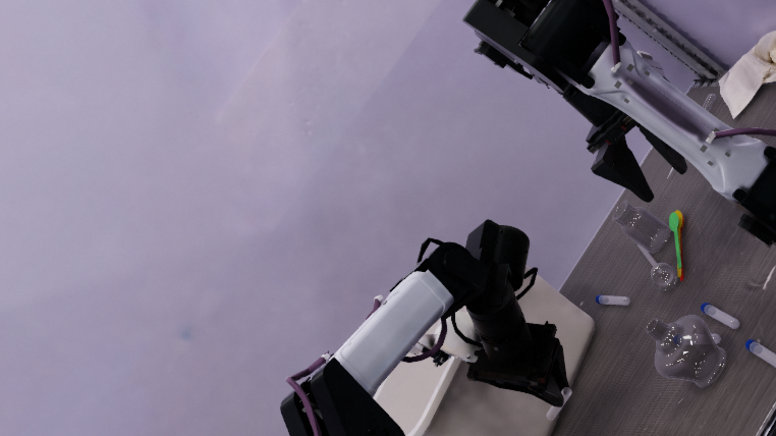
Input: Tell me the width of the clear glass container at x=688, y=338 in the real world.
Output: roughly 0.08 m
Input: quick check: the clear glass container at x=688, y=338 or the clear container at x=653, y=230 closer to cam?
Output: the clear glass container
